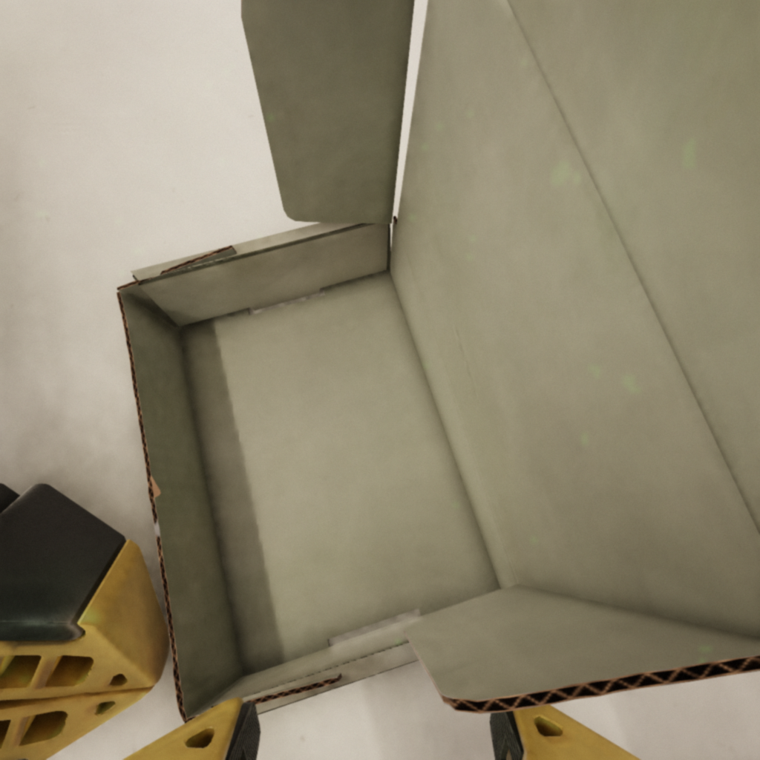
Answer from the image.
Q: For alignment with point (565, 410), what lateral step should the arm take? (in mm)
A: right 34
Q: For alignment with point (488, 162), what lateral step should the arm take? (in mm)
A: right 22
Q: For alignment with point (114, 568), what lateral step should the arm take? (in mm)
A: left 77
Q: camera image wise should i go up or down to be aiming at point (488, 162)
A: up
